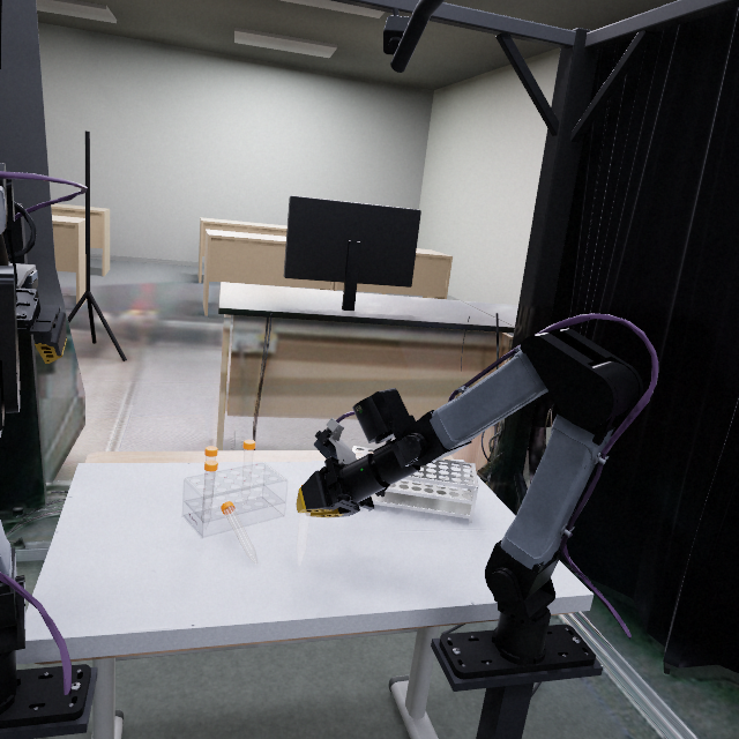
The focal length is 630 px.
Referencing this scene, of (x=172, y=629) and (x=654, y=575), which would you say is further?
(x=654, y=575)

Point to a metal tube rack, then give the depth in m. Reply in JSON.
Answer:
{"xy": [435, 498], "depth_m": 1.150}

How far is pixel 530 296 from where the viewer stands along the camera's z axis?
218.3 cm

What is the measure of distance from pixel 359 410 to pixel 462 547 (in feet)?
1.09

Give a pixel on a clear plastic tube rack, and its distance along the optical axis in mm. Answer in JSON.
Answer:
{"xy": [191, 505], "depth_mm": 1022}

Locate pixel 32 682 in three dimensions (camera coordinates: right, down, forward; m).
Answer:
(-0.363, 0.338, 0.678)

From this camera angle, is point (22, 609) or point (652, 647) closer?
point (22, 609)

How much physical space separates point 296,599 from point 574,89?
5.969 ft

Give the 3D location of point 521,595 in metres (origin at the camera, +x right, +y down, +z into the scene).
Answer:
(0.186, 0.277, 0.771)

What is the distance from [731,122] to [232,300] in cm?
176.9

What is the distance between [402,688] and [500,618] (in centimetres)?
92.7

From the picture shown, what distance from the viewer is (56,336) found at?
789 millimetres

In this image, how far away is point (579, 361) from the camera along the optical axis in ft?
2.21

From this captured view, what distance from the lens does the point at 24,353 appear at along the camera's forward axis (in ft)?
6.89

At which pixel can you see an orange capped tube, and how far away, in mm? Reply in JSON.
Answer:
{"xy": [241, 537], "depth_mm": 975}

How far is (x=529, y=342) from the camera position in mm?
710

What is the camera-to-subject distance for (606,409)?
661 mm

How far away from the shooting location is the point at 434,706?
1.60 metres

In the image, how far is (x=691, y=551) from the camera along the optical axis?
1.66 metres

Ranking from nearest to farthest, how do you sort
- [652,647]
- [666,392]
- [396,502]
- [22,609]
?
[22,609]
[396,502]
[666,392]
[652,647]
